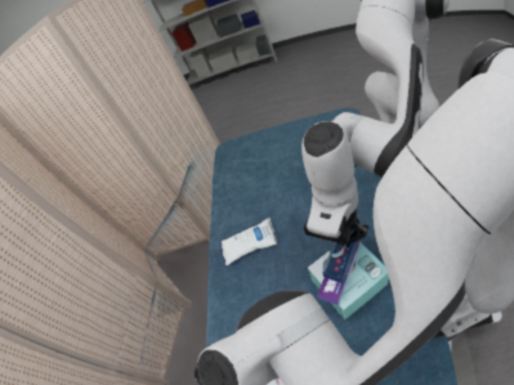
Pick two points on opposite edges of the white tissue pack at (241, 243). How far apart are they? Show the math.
True size ≈ 19.2 cm
Endpoints: (222, 252), (273, 230)
Size in the image = √((273 - 222)² + (252 - 230)²) = 56 px
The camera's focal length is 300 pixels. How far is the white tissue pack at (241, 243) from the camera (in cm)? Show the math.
Depth = focal length · true size / size in the image = 300 · 19.2 / 56 = 102.9 cm
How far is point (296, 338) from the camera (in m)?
0.327
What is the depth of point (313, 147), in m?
0.461
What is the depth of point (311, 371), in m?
0.307
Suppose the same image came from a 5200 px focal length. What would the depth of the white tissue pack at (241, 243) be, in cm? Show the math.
Depth = focal length · true size / size in the image = 5200 · 19.2 / 56 = 1782.9 cm
